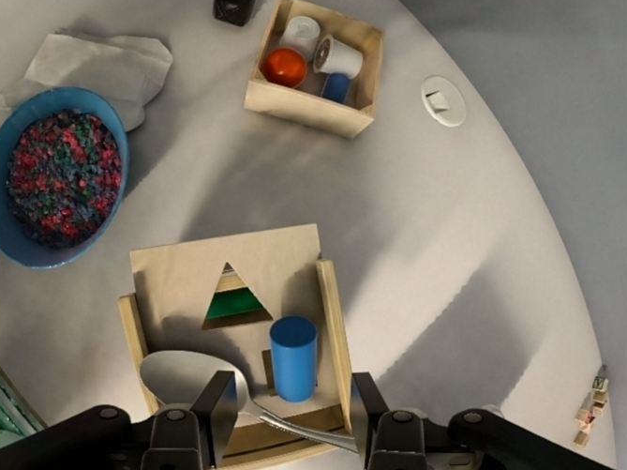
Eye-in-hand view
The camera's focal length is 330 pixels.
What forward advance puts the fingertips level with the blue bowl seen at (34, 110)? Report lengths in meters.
0.115
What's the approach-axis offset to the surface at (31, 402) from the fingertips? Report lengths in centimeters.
14.5
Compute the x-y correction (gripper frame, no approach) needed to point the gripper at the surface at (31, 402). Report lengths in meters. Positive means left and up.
(0.321, -0.130)
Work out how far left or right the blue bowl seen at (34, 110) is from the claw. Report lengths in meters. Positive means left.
0.270
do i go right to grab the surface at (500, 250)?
Yes.
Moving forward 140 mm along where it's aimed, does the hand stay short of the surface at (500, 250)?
Yes.
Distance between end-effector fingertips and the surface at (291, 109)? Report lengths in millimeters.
290
